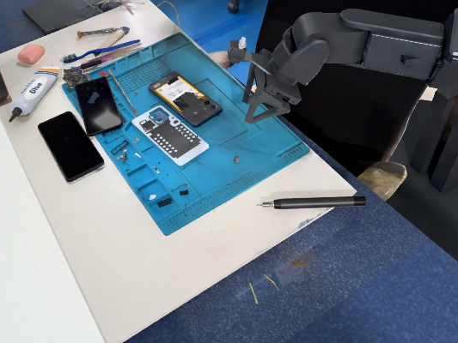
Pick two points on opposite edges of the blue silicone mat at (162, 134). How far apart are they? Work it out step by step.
Actual size ≈ 30.9 cm
Endpoints: (113, 163), (243, 87)
Apparent size = √((243 − 113)² + (163 − 87)²) = 151 px
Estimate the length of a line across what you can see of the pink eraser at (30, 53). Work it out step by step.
Actual size ≈ 5.8 cm
Endpoints: (22, 62), (39, 45)
Apparent size = √((39 − 22)² + (62 − 45)²) = 24 px
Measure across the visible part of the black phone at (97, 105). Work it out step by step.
Actual size ≈ 7.1 cm
Endpoints: (80, 111), (115, 101)
Apparent size = √((115 − 80)² + (111 − 101)²) = 36 px
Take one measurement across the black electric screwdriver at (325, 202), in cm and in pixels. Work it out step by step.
Actual size ≈ 17.4 cm
Endpoints: (257, 204), (365, 201)
Apparent size = √((365 − 257)² + (204 − 201)²) = 108 px
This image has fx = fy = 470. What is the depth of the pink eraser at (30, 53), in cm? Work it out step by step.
Depth = focal length × actual size / apparent size = 470 × 5.8 / 24 = 113.6 cm
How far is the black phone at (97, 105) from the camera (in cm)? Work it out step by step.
Depth = focal length × actual size / apparent size = 470 × 7.1 / 36 = 92.7 cm
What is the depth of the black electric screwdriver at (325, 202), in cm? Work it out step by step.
Depth = focal length × actual size / apparent size = 470 × 17.4 / 108 = 75.7 cm
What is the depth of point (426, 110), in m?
1.860
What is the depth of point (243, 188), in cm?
80.7
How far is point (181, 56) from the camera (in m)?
1.075
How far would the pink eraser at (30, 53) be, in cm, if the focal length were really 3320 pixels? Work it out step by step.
Depth = focal length × actual size / apparent size = 3320 × 5.8 / 24 = 802.3 cm
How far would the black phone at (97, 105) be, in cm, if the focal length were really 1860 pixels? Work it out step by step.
Depth = focal length × actual size / apparent size = 1860 × 7.1 / 36 = 366.8 cm
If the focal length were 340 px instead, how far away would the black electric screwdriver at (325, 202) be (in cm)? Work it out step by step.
Depth = focal length × actual size / apparent size = 340 × 17.4 / 108 = 54.8 cm
